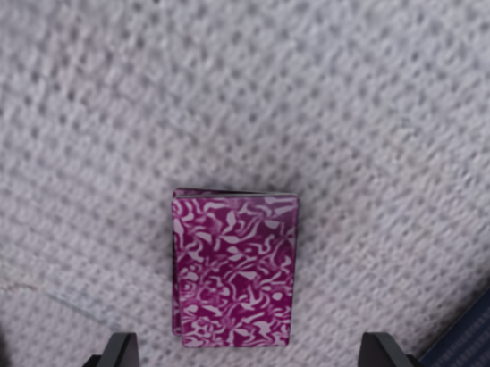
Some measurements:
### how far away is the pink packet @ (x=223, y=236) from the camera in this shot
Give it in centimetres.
About 10.4 centimeters.

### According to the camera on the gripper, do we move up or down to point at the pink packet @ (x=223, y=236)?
Move up in the image.

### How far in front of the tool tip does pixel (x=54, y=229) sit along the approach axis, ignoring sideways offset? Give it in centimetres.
About 3.4 centimeters, forward only.

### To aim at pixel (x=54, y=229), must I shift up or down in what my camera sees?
In the picture, up.

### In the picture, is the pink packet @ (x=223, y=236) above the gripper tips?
Yes.

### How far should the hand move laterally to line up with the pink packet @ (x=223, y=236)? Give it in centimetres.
Something like 0.9 centimeters to the left.

